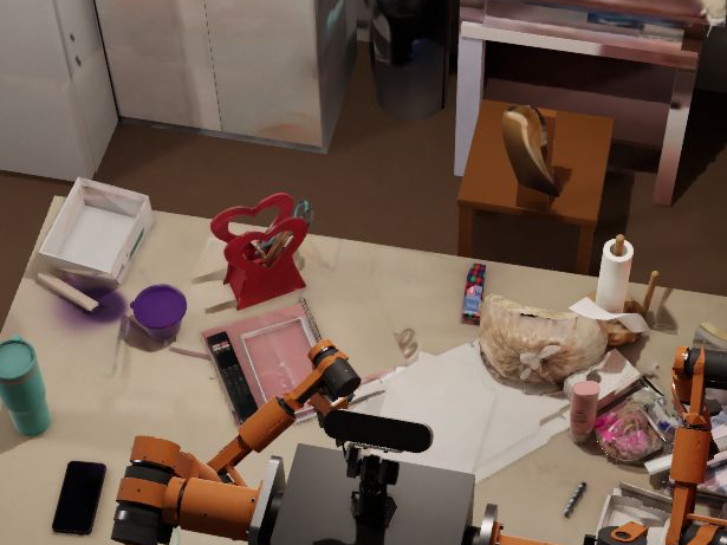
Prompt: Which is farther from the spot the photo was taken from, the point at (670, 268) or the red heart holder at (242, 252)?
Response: The point at (670, 268).

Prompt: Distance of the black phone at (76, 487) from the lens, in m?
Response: ~3.22 m.

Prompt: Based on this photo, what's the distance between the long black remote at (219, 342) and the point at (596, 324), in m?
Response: ~0.78 m.

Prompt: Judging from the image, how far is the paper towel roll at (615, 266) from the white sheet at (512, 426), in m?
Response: ~0.38 m.

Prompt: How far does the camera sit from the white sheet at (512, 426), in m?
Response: ~3.29 m.

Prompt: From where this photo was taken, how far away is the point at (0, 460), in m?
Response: ~3.28 m.

